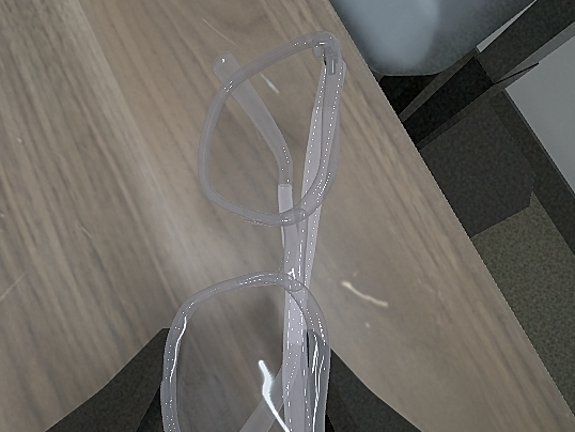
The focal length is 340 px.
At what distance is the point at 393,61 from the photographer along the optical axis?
44.2 cm

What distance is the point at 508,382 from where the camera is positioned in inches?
5.94

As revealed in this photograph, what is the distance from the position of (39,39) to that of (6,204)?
0.08m

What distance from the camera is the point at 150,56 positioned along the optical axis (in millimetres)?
153

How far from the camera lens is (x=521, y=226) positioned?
46.40 inches

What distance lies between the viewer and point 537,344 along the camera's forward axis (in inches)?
43.50

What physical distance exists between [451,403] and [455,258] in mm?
58

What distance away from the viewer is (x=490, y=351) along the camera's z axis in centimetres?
15.2

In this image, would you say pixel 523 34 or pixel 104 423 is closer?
pixel 104 423

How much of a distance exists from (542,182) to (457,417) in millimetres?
1248

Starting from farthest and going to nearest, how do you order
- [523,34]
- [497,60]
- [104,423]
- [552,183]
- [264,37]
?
[552,183] → [497,60] → [523,34] → [264,37] → [104,423]

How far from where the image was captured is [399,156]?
6.46 inches

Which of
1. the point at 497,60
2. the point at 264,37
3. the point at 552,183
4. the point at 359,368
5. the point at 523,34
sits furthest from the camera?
the point at 552,183

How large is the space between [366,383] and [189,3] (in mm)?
186

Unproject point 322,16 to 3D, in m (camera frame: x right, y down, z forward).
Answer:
(0.015, -0.095, 0.173)

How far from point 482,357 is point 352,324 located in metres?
0.06

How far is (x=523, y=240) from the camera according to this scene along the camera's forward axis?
1.17 m

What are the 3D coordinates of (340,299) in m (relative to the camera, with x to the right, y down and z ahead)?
(0.020, 0.035, 0.146)

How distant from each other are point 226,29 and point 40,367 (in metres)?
0.17

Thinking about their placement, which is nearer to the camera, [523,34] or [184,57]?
[184,57]

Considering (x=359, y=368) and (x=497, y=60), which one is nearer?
(x=359, y=368)

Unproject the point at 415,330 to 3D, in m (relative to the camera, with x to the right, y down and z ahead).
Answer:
(0.051, 0.048, 0.148)

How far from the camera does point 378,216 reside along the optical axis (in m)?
0.16
